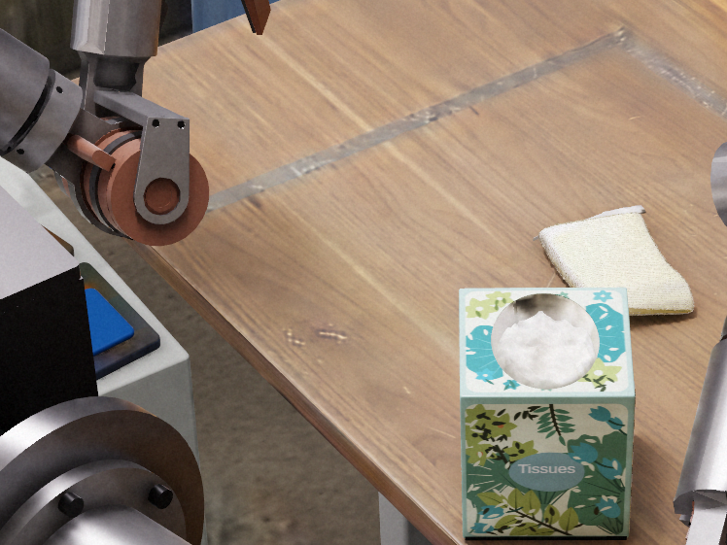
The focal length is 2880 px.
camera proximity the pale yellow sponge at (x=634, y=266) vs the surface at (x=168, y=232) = The surface at (x=168, y=232).
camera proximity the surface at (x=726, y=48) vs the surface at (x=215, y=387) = The surface at (x=726, y=48).
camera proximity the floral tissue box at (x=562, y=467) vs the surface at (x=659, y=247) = The floral tissue box at (x=562, y=467).
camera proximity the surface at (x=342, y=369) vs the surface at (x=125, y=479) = The surface at (x=125, y=479).
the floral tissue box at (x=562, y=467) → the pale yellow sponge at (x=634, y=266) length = 0.28 m.
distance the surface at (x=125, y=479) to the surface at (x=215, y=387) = 2.13 m.
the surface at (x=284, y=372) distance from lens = 2.08 m.
